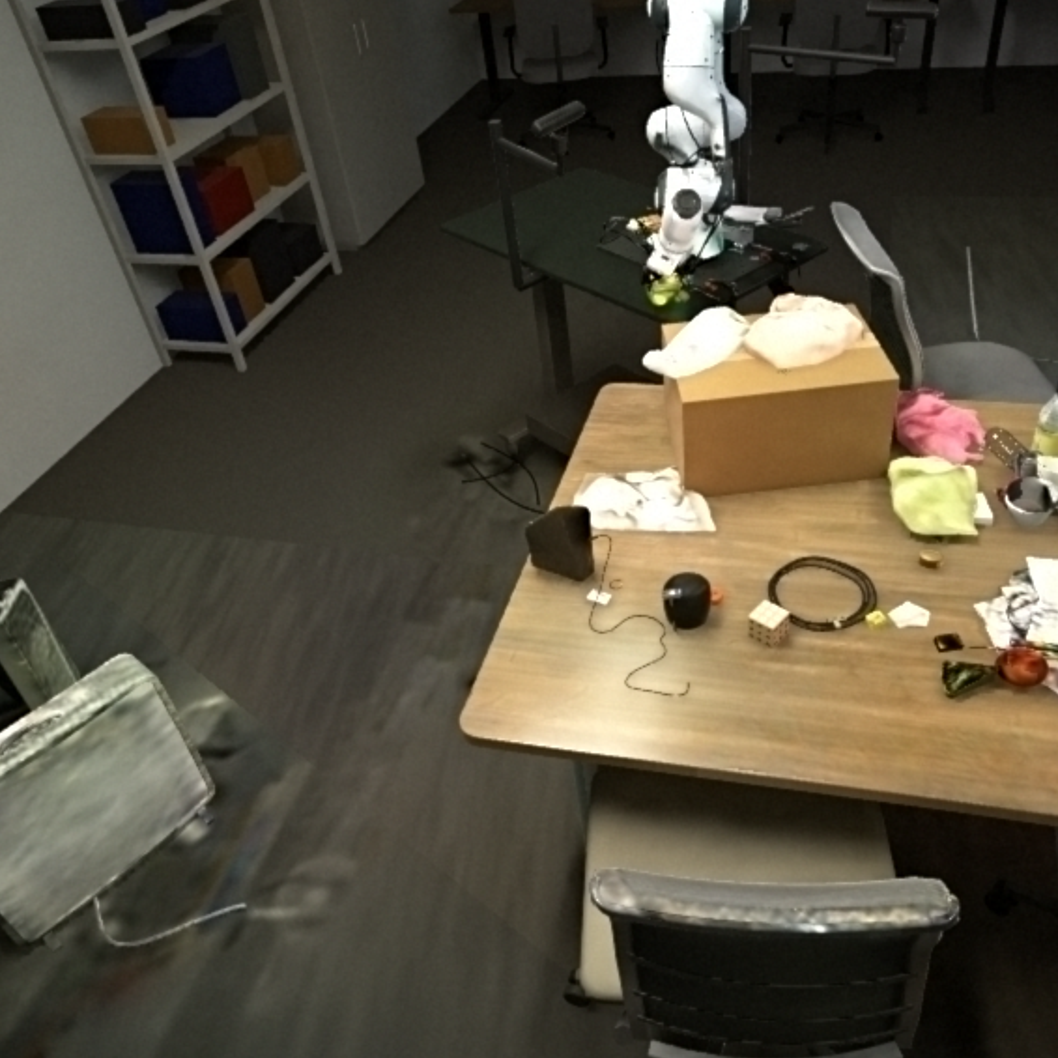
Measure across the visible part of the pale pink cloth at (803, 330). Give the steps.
True size ≈ 25.1 cm
Edge pixels: (751, 330), (863, 330)
Apparent size = 863 - 751 = 112 px
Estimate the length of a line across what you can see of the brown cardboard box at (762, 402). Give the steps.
True size ≈ 53.0 cm
Edge pixels: (665, 413), (898, 387)
Apparent size = √((898 - 665)² + (413 - 387)²) = 234 px
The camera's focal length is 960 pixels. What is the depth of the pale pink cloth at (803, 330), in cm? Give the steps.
Depth = focal length · true size / apparent size = 960 · 25.1 / 112 = 215.1 cm
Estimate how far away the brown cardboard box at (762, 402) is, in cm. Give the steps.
Depth = focal length · true size / apparent size = 960 · 53.0 / 234 = 217.4 cm
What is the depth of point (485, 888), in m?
2.29
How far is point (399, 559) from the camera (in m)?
3.25
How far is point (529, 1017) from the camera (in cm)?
205.5
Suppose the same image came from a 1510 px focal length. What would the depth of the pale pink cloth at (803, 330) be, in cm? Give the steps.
Depth = focal length · true size / apparent size = 1510 · 25.1 / 112 = 338.4 cm
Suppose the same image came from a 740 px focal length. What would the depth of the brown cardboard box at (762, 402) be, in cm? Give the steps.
Depth = focal length · true size / apparent size = 740 · 53.0 / 234 = 167.6 cm
